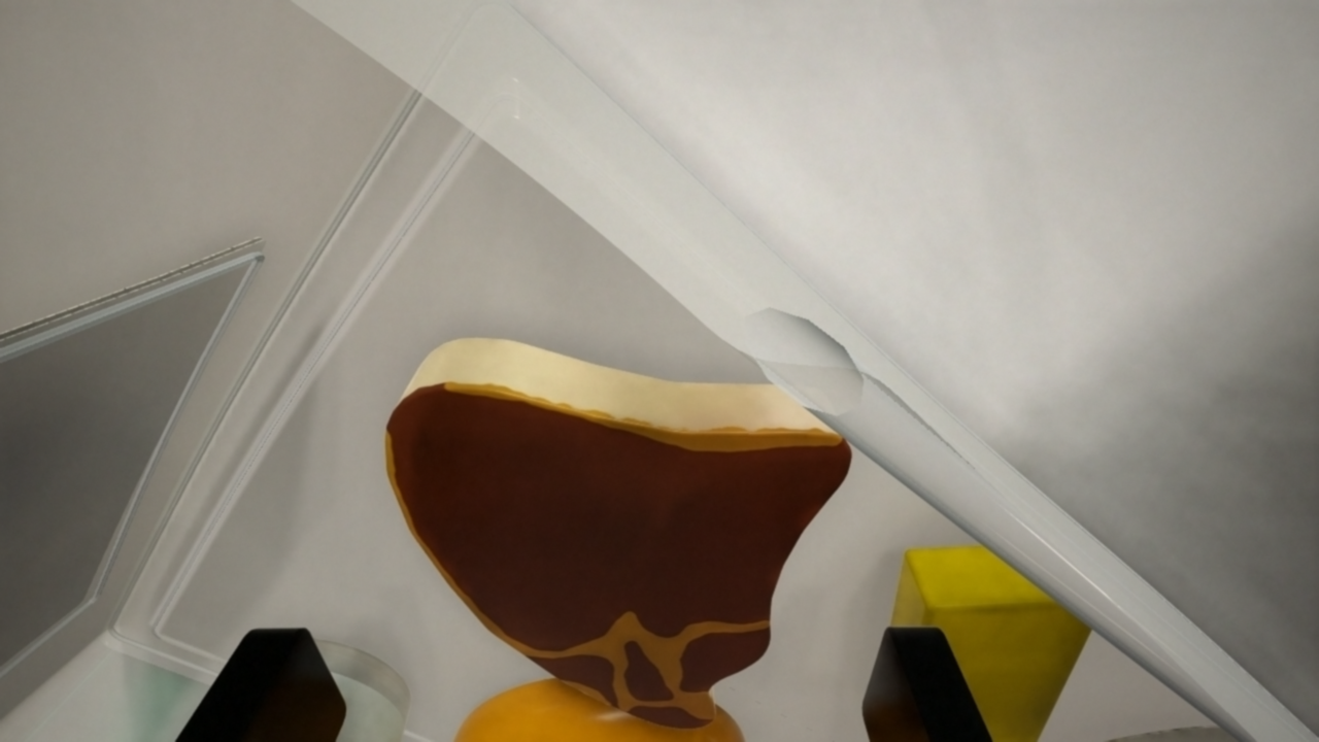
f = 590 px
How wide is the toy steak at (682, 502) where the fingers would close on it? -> 0.064 m
